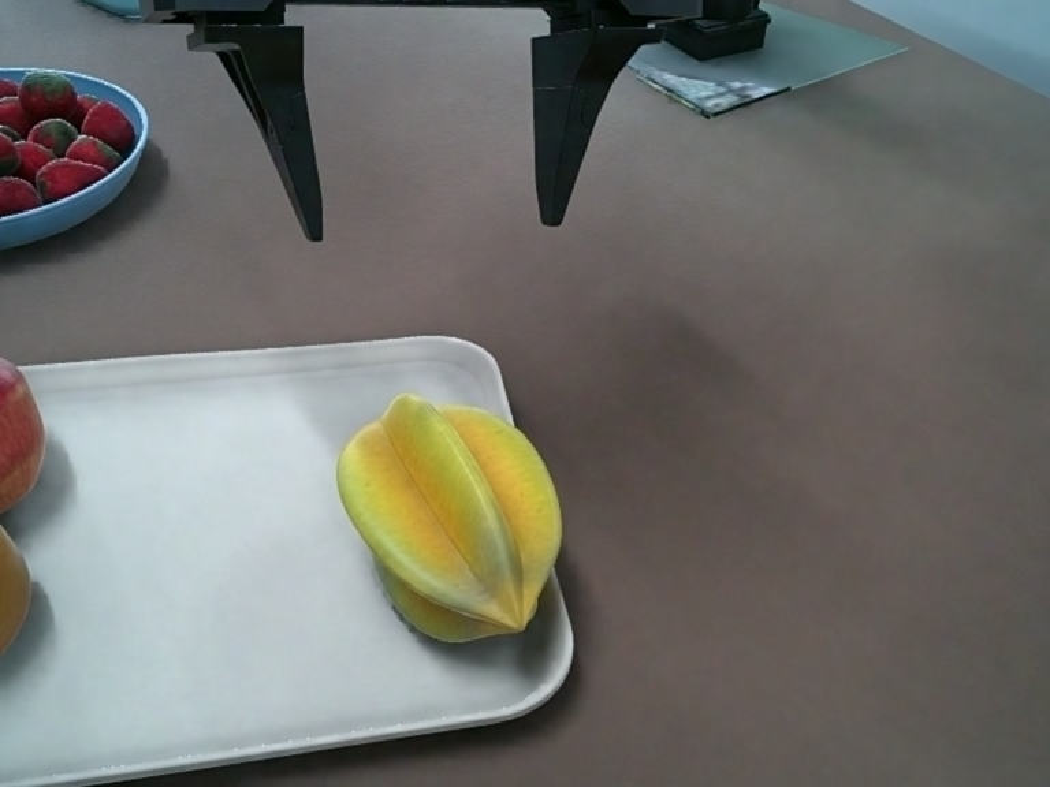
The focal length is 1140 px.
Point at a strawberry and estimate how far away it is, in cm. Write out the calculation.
Location: (54, 94)
Opposite edges: (18, 100), (76, 94)
Size in pixels = sqrt((76 - 18)**2 + (100 - 94)**2) = 58 px
Real size ~ 3.2 cm
Depth = focal length * real size / size in pixels = 1140 * 3.2 / 58 = 62.9 cm
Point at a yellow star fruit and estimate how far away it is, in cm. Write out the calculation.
Location: (455, 511)
Opposite edges: (370, 556), (546, 470)
Size in pixels = sqrt((546 - 370)**2 + (556 - 470)**2) = 196 px
Real size ~ 7.3 cm
Depth = focal length * real size / size in pixels = 1140 * 7.3 / 196 = 42.5 cm
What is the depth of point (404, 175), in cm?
70.7
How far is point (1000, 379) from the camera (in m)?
0.569
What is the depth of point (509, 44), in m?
0.870
